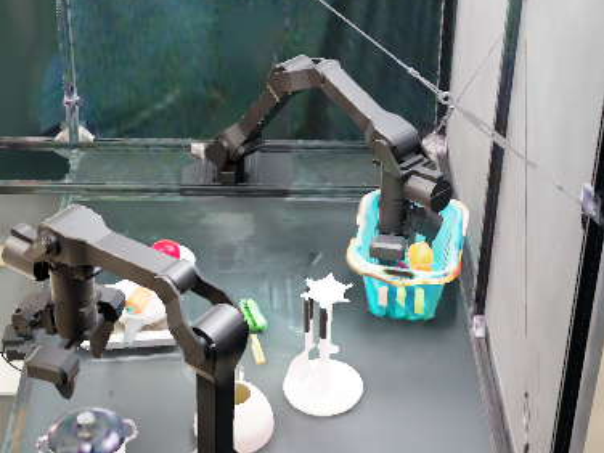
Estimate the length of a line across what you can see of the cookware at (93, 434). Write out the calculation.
True size ~ 11.3 cm
Endpoints: (48, 434), (126, 434)
Apparent size = 126 - 48 = 78 px
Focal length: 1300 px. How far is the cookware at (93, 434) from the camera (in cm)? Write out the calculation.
Distance = focal length * true size / apparent size = 1300 * 11.3 / 78 = 188.3 cm
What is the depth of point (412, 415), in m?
2.07
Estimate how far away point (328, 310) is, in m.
2.01
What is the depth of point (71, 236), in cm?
166.0
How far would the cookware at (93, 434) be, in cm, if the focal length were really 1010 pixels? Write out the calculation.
Distance = focal length * true size / apparent size = 1010 * 11.3 / 78 = 146.3 cm
